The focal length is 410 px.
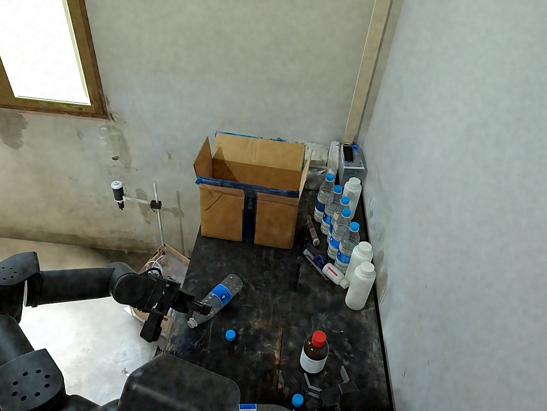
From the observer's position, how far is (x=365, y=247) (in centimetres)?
134.2

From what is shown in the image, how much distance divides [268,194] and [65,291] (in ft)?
2.188

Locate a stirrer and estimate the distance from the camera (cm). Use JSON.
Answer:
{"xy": [118, 195], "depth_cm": 205.3}

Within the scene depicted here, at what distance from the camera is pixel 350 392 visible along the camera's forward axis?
0.929m

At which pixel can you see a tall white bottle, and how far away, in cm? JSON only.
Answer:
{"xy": [356, 287], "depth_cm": 131.1}

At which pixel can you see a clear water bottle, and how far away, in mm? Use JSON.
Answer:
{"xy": [222, 299], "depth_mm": 1308}

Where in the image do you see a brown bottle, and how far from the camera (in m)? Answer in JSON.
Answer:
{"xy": [313, 362], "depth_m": 1.143}

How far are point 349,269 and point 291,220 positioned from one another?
10.25 inches

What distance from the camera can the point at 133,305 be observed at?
993 millimetres

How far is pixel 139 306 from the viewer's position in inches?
39.59

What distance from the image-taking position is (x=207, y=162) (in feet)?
4.919

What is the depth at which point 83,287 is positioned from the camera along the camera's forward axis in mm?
954

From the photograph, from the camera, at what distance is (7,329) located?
29.59 inches

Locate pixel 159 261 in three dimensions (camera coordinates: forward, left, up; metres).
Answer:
(2.208, 0.609, -0.300)

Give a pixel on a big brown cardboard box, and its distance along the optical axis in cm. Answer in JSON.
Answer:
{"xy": [256, 194], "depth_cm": 138.4}

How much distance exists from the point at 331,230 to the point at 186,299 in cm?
62.6

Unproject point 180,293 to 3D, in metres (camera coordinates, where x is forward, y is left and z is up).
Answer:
(1.155, 0.259, -0.246)

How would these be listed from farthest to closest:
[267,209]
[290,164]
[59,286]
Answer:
[290,164] → [267,209] → [59,286]

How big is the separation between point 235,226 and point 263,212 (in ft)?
0.447

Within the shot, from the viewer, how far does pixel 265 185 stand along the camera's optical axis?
160.9 cm

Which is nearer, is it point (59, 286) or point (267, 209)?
point (59, 286)

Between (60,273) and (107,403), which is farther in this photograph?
(60,273)
